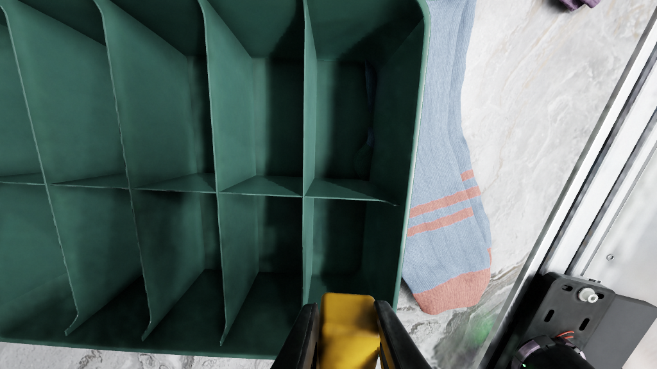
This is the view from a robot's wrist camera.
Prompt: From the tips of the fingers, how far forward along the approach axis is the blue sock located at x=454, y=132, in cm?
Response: 14.0 cm

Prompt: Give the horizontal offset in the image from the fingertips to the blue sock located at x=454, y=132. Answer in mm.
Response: right: 107 mm

